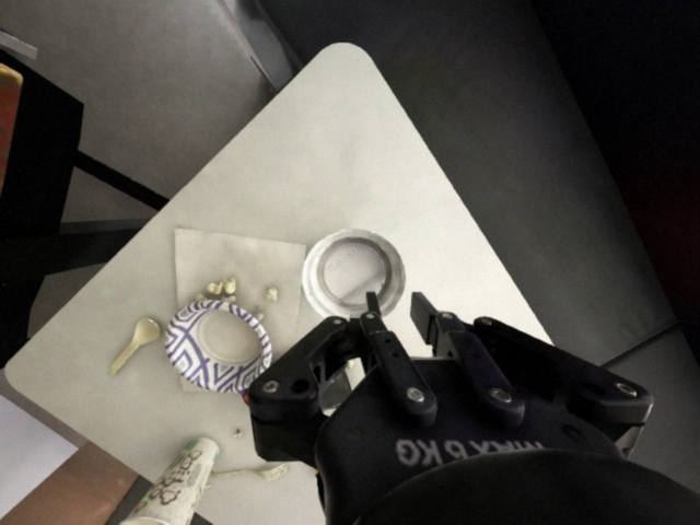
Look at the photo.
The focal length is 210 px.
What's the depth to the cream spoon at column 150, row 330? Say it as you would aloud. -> Thirty-four centimetres
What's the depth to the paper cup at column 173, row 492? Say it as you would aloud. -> Thirty-one centimetres
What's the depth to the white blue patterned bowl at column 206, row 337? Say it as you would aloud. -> Thirty-four centimetres
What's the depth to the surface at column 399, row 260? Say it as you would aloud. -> Nineteen centimetres
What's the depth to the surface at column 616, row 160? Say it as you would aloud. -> Fifty centimetres
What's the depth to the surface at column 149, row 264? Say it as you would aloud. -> Thirty-one centimetres
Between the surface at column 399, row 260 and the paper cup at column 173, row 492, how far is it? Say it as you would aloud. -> Forty-seven centimetres
